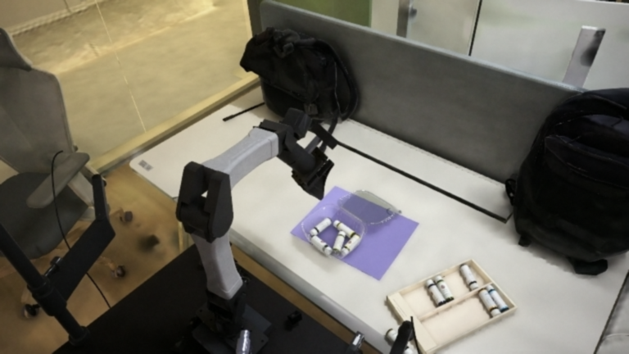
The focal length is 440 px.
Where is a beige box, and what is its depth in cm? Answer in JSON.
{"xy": [446, 329], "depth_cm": 113.3}
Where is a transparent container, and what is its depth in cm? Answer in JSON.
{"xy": [346, 211], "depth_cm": 138.2}
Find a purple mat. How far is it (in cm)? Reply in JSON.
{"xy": [374, 247], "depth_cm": 134.4}
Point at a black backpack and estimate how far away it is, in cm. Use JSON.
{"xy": [301, 73], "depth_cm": 168.1}
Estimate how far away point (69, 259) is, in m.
1.03
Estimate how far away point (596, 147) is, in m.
1.09
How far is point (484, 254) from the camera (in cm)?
130.4
